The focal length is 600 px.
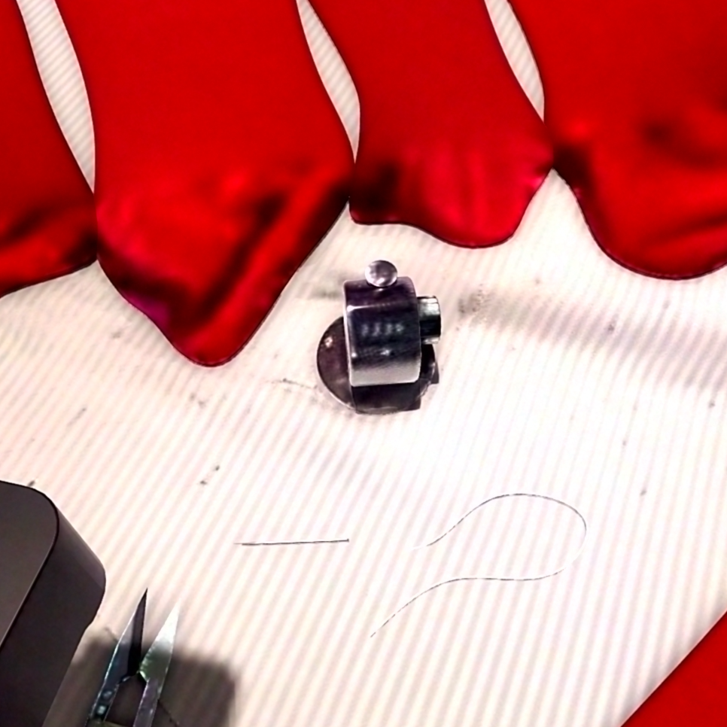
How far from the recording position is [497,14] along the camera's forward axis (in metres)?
0.406

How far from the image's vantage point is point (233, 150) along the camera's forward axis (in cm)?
32.7

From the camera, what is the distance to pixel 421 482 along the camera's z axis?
26.5 cm

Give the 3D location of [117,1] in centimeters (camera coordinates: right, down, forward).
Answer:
(-15.6, -23.0, 37.9)

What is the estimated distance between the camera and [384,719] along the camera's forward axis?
0.225 metres

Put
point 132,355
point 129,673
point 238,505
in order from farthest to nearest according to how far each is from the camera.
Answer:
point 132,355 > point 238,505 > point 129,673

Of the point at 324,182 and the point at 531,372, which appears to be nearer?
the point at 531,372

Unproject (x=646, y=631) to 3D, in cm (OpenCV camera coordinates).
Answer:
(11.3, 10.7, 24.1)

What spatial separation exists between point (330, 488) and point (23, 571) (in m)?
0.171

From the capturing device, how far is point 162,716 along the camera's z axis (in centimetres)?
22.4

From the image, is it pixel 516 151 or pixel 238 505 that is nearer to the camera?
pixel 238 505

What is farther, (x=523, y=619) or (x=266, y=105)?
(x=266, y=105)

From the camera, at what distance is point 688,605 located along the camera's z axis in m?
0.245

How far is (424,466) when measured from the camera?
0.268 meters

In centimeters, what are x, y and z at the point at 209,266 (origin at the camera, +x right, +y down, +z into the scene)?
(-7.7, -4.9, 29.9)

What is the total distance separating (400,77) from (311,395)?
0.676 ft

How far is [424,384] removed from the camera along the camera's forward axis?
11.03 inches

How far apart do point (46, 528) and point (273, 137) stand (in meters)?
0.276

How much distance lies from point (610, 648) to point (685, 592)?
0.040 m

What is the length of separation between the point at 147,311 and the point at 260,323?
0.055m

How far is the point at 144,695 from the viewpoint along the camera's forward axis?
22.3 cm

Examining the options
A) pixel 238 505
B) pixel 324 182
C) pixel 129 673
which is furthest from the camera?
pixel 324 182

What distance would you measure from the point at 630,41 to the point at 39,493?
417mm
